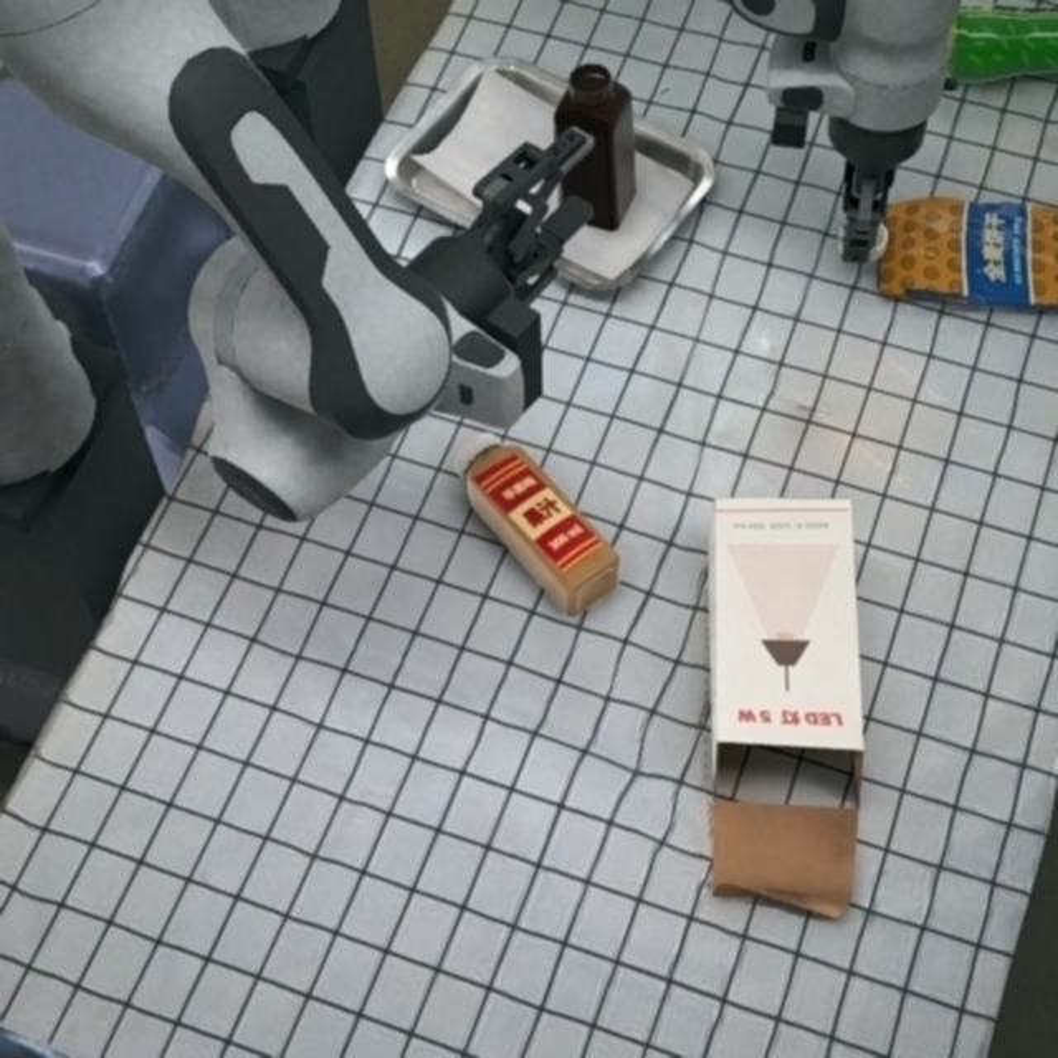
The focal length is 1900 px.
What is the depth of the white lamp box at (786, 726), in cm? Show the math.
Physical size ≈ 29.3 cm
Edges: (783, 497), (789, 904)
Size in the image = √((789 - 783)² + (904 - 497)²) = 407 px
Depth = focal length × physical size / size in the image = 1900 × 29.3 / 407 = 136.8 cm
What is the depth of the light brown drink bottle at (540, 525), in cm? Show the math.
Physical size ≈ 14.4 cm
Edges: (480, 456), (603, 596)
Size in the image = √((603 - 480)² + (596 - 456)²) = 186 px
Depth = focal length × physical size / size in the image = 1900 × 14.4 / 186 = 147.1 cm
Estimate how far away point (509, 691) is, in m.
1.41
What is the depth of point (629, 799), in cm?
136.4
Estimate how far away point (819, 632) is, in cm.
133.6
